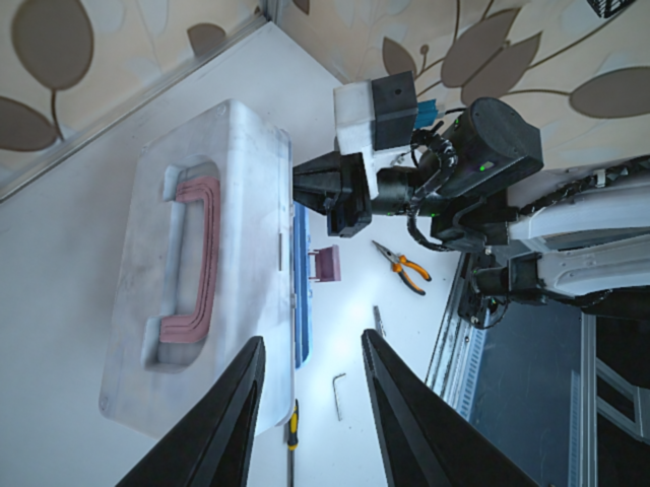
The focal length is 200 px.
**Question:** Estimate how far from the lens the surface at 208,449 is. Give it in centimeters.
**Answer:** 4.5

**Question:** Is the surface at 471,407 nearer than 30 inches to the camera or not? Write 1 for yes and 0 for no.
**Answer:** 1

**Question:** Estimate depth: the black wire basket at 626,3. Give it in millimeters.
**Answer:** 204

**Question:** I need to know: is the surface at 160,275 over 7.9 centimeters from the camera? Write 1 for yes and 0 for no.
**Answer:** 1

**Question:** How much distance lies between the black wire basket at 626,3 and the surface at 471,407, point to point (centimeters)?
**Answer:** 62.9

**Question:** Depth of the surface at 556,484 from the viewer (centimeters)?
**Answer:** 44.6

